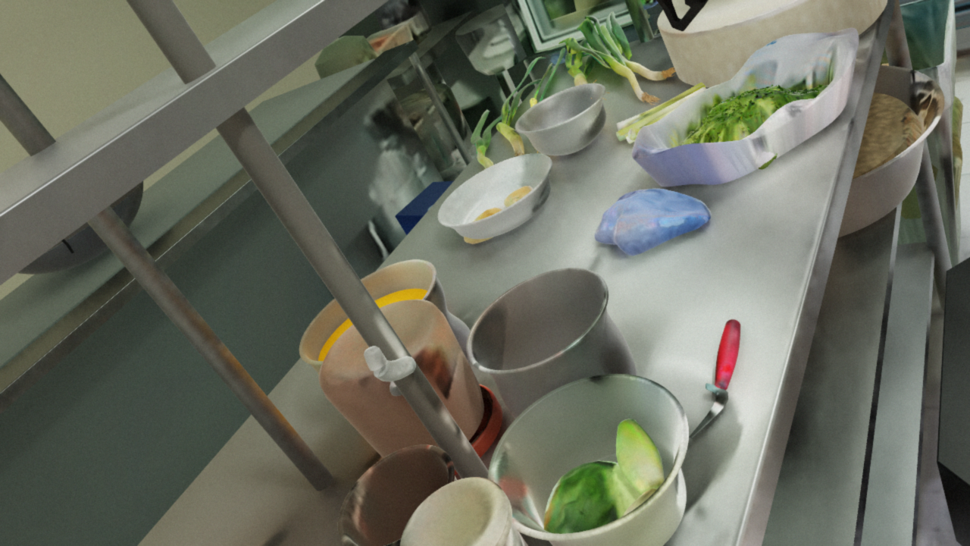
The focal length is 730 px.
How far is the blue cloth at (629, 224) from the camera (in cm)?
96.2
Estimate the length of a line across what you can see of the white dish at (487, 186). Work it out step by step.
Actual span ≈ 18.6 cm
Edges: (445, 226), (550, 173)
Apparent span = √((550 - 445)² + (226 - 173)²) = 118 px
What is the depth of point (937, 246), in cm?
163.3
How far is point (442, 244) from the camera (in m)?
1.270
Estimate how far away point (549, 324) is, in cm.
82.6
